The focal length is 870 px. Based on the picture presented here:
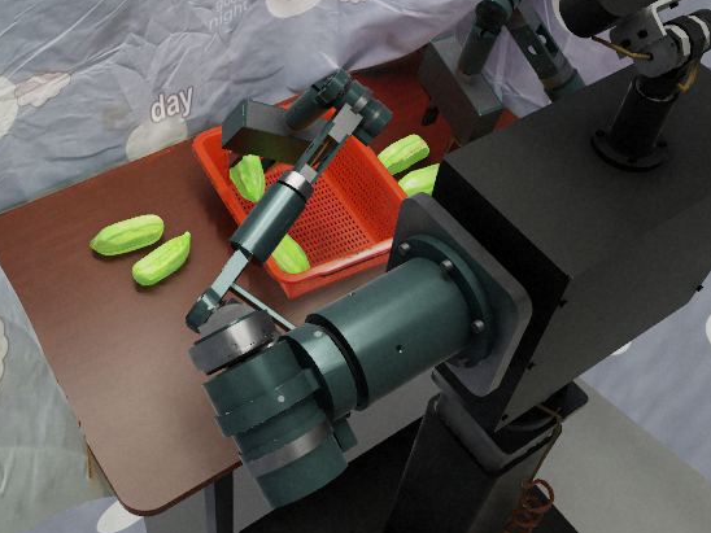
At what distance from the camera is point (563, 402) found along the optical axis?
113.2 cm

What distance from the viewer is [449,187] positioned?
784 millimetres

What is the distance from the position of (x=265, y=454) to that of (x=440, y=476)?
0.642 metres

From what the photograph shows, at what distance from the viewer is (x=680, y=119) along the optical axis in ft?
2.748

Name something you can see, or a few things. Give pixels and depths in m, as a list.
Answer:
- green bitter melon (127, 239): 1.370 m

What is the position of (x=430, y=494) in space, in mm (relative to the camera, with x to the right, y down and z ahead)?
(113, 346, 1322)

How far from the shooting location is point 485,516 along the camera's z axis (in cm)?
130.1

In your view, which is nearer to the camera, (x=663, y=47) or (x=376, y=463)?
(x=663, y=47)

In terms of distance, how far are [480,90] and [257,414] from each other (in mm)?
775

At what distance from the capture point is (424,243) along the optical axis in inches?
30.03

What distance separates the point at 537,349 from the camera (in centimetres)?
78.9

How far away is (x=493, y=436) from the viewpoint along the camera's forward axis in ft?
3.578

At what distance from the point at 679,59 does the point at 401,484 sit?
88.1 cm

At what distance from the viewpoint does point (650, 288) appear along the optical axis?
0.886 metres

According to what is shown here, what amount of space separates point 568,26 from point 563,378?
386mm

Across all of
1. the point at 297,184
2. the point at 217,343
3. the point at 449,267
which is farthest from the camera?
the point at 297,184

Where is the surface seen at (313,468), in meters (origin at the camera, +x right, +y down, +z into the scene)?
(-0.033, 0.158, 0.676)

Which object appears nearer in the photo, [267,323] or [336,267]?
[267,323]
